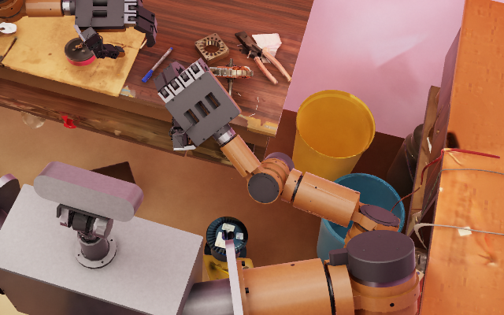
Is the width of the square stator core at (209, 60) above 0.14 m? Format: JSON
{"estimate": false}
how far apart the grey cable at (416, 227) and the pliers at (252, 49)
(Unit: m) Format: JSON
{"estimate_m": 0.69}
